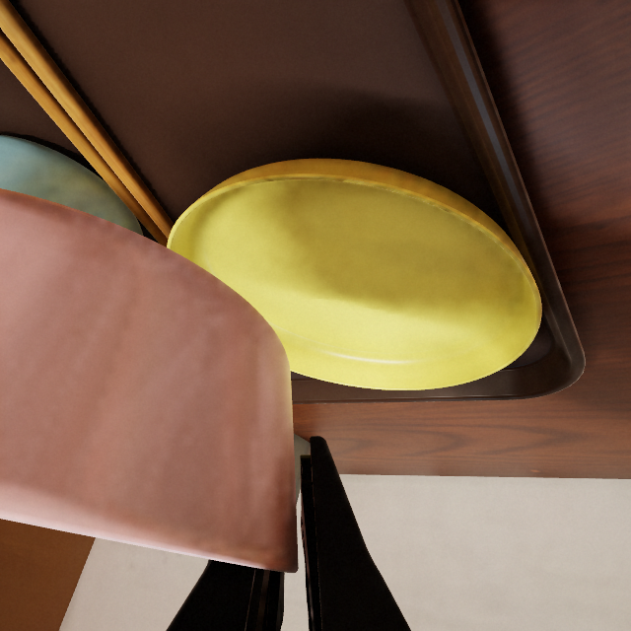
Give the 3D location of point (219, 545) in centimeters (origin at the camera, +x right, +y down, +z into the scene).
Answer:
(-1.3, 3.1, 7.0)

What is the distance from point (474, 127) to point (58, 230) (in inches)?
5.39

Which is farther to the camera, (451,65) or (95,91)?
(95,91)

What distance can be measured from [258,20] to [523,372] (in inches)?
9.68

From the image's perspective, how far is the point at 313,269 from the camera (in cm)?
27.0

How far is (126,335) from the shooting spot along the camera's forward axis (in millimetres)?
72

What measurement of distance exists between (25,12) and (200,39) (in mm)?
64

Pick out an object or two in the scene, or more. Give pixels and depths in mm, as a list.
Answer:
- yellow plate [457,306]: 269 mm
- wooden chopstick [115,158]: 224 mm

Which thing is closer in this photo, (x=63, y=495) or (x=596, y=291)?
(x=63, y=495)

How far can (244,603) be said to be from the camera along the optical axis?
0.074 metres

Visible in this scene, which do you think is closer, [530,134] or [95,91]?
[530,134]

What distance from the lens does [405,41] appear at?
0.522 ft

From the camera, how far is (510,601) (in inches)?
18.30

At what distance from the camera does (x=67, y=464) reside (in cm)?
6.0

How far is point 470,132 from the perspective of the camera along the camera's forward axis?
0.176 m

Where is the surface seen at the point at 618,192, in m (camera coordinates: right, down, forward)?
(0.116, -0.047, 0.196)

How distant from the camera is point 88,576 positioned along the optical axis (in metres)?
0.928

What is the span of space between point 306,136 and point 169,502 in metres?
0.164
